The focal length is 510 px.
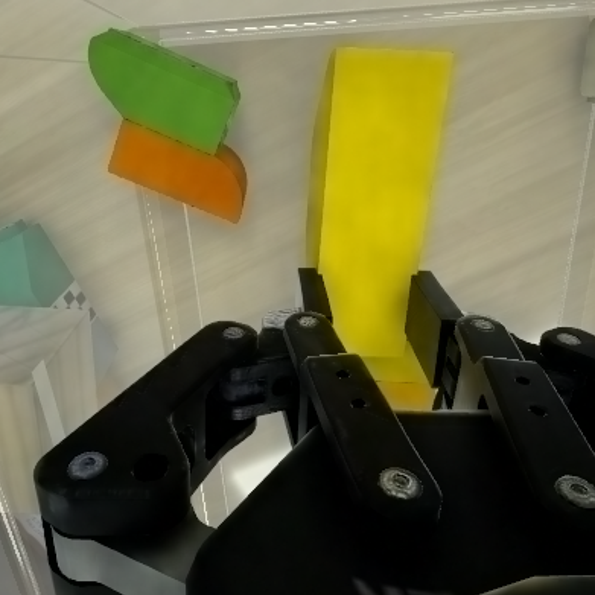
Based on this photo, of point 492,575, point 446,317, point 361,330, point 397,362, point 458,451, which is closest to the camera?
point 492,575

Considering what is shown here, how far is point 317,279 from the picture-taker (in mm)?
156

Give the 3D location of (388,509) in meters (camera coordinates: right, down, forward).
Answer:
(0.012, 0.028, 0.069)

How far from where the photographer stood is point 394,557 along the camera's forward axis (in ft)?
0.230

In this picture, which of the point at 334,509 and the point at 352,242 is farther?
the point at 352,242

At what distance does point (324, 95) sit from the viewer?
0.488ft

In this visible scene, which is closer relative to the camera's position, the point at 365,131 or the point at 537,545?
the point at 537,545

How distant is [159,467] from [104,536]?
0.040 ft

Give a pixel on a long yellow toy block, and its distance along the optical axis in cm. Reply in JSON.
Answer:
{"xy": [365, 128], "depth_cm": 14.1}

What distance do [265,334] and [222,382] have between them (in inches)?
0.67

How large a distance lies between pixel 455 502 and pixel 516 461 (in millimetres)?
12

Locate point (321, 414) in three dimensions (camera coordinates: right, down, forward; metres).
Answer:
(0.004, 0.020, 0.091)

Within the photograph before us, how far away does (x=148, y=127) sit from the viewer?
16.1 centimetres

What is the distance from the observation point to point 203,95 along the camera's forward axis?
158 millimetres

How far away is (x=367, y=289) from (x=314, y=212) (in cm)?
3.2

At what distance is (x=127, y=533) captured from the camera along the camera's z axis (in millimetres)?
77

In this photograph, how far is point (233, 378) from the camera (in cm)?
11.7

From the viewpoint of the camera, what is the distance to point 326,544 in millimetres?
71
